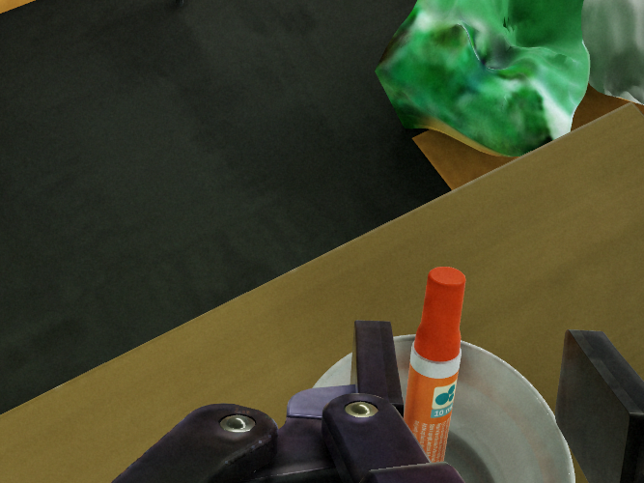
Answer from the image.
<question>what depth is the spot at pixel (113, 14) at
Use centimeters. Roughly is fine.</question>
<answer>147 centimeters from the camera.</answer>
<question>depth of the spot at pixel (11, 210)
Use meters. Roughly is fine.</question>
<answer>Depth: 1.27 meters.</answer>
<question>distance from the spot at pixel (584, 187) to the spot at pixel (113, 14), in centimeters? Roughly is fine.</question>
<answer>~124 centimeters</answer>
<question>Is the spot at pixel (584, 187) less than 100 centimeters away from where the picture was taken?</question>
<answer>yes</answer>
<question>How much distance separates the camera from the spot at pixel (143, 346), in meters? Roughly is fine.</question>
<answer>Looks like 0.37 meters.</answer>
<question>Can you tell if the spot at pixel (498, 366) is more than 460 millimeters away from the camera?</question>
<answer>no</answer>
